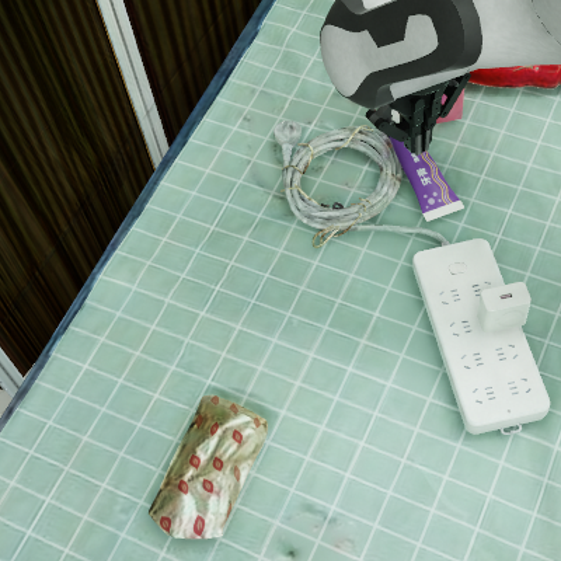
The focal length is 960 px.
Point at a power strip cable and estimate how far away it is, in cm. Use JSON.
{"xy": [391, 229], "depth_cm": 119.6}
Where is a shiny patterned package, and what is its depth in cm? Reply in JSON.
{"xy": [206, 450], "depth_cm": 103.8}
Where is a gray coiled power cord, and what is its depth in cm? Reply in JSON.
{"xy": [314, 216], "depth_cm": 122.0}
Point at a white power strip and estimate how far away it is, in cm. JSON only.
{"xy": [485, 400], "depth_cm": 103.8}
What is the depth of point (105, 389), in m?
1.132
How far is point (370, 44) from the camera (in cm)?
76.1
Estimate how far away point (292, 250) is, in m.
1.205
